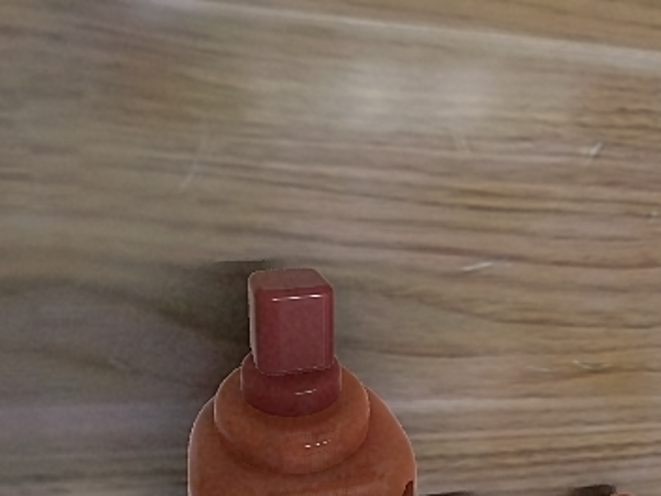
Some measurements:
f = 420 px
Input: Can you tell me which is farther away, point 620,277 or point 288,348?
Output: point 620,277
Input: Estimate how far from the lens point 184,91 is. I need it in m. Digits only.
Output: 0.096
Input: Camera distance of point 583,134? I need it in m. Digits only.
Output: 0.125
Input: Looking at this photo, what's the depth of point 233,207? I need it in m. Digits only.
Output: 0.106
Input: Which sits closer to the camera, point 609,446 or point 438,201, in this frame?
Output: point 438,201
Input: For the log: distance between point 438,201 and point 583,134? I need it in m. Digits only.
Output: 0.046
